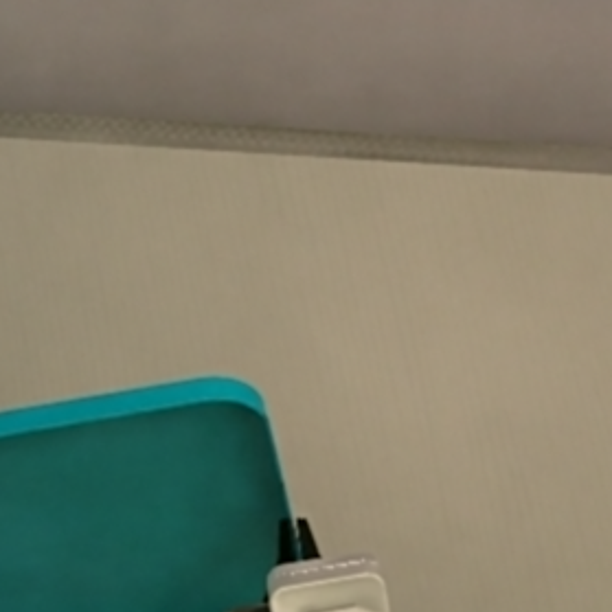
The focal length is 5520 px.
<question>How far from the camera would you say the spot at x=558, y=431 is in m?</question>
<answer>In this image, the depth of the spot at x=558, y=431 is roughly 2.54 meters.</answer>
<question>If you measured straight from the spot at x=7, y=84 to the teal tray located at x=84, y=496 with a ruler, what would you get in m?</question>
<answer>Straight-line distance, the spot at x=7, y=84 to the teal tray located at x=84, y=496: 0.48 meters.</answer>
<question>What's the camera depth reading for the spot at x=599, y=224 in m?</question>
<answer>The spot at x=599, y=224 is at a depth of 2.63 meters.</answer>
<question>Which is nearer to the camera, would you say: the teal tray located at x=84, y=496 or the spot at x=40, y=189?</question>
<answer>When the teal tray located at x=84, y=496 and the spot at x=40, y=189 are compared by distance to the camera, the closer is the teal tray located at x=84, y=496.</answer>
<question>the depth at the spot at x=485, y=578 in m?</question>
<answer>By my estimate, the spot at x=485, y=578 is 2.48 meters from the camera.</answer>
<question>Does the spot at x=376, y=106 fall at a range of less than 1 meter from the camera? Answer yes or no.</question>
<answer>no</answer>
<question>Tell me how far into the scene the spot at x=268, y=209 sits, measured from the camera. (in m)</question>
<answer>The spot at x=268, y=209 lies at roughly 2.57 meters from the camera.</answer>
